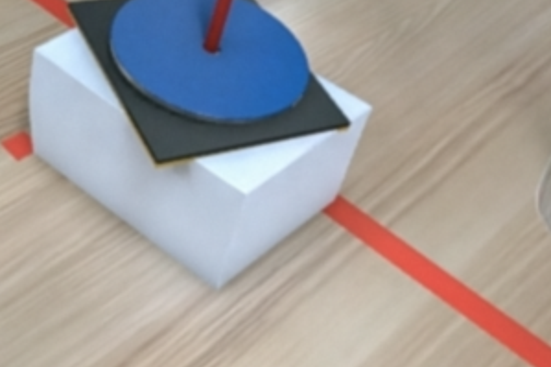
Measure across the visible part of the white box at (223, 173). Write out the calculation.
Physical size ≈ 18.6 cm
Endpoints: (31, 136), (337, 195)
Size in pixels = √((337 − 31)² + (195 − 136)²) = 312 px
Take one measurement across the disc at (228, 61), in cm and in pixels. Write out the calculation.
Physical size ≈ 11.0 cm
Endpoints: (112, 26), (305, 85)
Size in pixels = √((305 − 112)² + (85 − 26)²) = 202 px
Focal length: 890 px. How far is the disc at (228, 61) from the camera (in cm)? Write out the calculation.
Depth = focal length × physical size / size in pixels = 890 × 11.0 / 202 = 48.5 cm
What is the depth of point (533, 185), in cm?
58.5
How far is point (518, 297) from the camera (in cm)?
51.6
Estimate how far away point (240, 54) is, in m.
0.488
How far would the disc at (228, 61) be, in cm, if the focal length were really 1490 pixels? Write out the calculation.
Depth = focal length × physical size / size in pixels = 1490 × 11.0 / 202 = 81.1 cm
